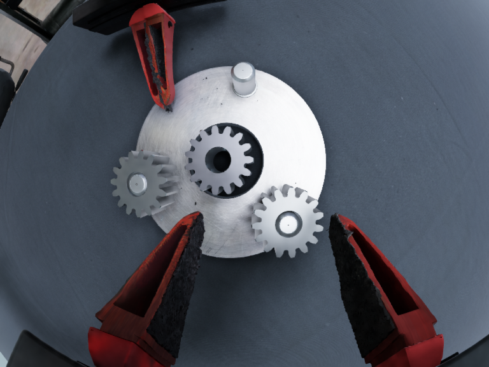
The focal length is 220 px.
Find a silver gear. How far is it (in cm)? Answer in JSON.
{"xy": [264, 221], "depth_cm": 12.1}
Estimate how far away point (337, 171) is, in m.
0.150
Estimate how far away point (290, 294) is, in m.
0.158
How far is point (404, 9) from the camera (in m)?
0.134
